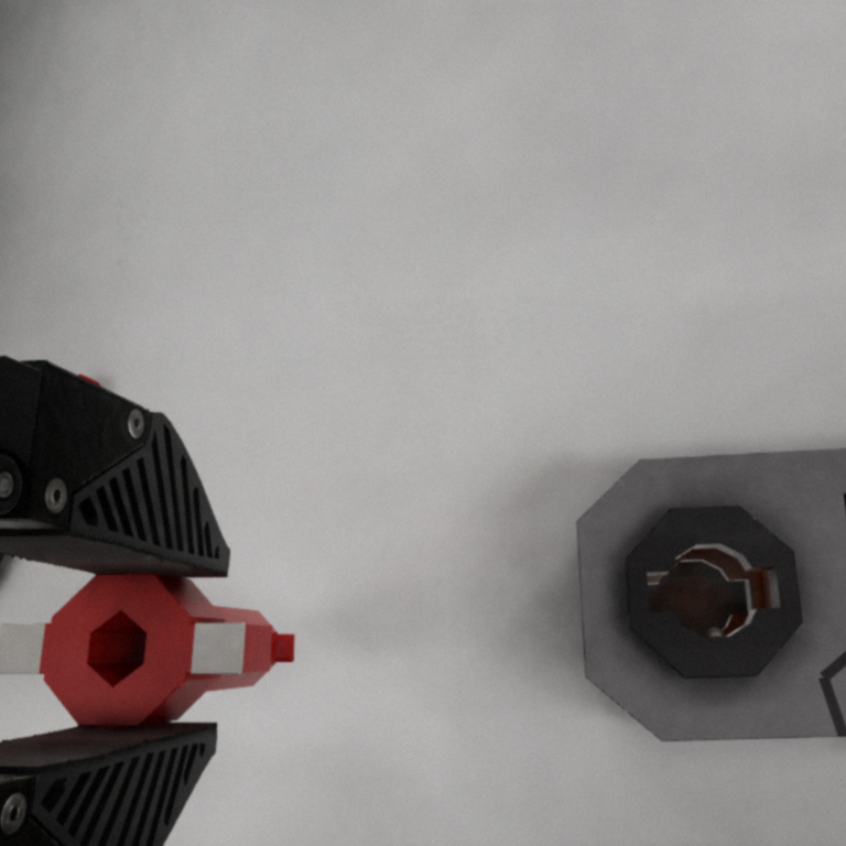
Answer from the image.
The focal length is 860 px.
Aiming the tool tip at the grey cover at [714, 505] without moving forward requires 13 centimetres right and 4 centimetres up.
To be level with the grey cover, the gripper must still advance 5 centimetres.
